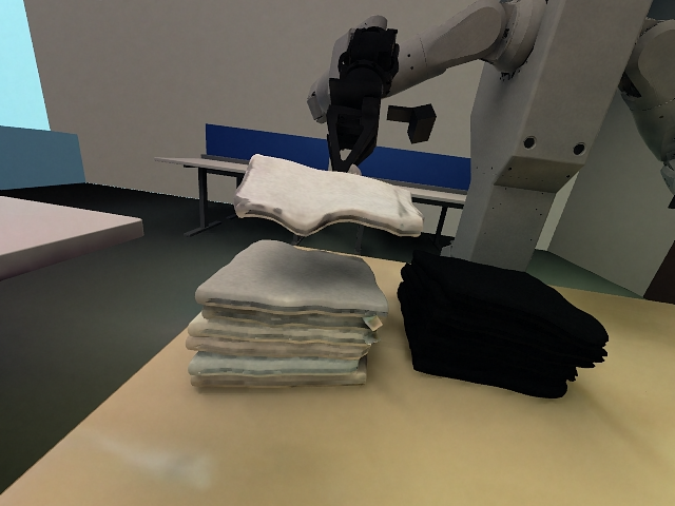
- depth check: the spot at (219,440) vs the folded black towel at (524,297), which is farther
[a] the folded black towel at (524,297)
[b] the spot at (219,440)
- a
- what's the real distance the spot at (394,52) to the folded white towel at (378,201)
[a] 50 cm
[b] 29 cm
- b
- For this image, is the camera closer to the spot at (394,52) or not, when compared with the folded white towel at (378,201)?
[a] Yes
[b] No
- b
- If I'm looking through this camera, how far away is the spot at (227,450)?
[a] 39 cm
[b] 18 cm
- b
